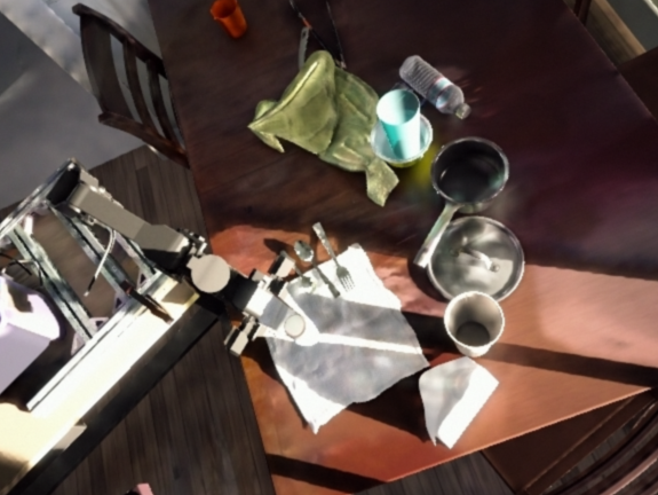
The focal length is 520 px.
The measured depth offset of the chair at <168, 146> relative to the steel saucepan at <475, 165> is 8.1 inches.
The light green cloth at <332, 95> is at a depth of 47.9 inches.
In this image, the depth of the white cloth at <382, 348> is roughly 41.5 inches.
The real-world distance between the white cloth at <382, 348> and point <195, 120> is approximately 30.9 inches.
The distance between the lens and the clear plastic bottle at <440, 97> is 45.4 inches.
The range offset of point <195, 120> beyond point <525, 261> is 13.0 inches.
